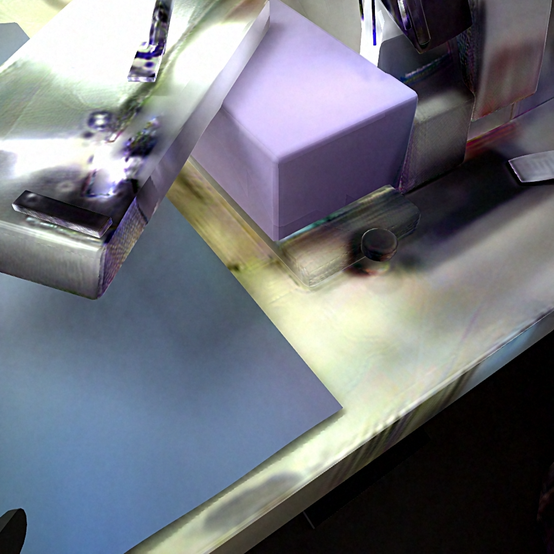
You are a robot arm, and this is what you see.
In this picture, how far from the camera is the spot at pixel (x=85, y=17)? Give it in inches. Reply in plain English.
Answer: The spot at pixel (x=85, y=17) sits about 14.5 inches away.
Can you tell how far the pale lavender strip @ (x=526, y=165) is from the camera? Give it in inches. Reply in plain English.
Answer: That's 16.7 inches.
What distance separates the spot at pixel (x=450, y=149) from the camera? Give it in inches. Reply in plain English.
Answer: About 16.1 inches from the camera.
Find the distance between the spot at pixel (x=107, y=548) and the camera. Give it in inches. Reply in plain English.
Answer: 10.2 inches, roughly.
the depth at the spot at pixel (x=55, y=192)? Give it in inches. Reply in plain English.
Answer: It's about 10.5 inches away.
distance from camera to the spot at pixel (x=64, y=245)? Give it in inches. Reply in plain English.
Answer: Maybe 9.9 inches.
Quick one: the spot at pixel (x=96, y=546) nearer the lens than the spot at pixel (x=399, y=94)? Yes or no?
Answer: yes
